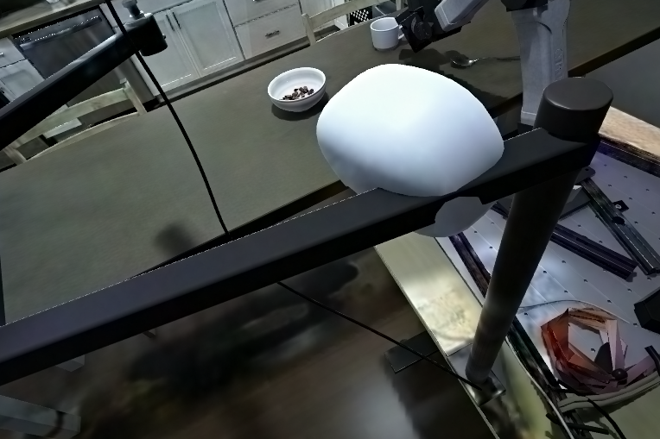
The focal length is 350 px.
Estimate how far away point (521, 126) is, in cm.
62.8
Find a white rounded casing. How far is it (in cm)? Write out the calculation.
Pixel: (367, 131)
Edges: (339, 178), (469, 91)
Size in pixels = √((469 − 339)² + (178 − 91)²) = 156 px
Actual size ≈ 8.8 cm
Distance = focal length × actual size / size in pixels = 350 × 8.8 / 156 = 19.7 cm
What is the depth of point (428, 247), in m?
0.685
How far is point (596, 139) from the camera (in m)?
0.177
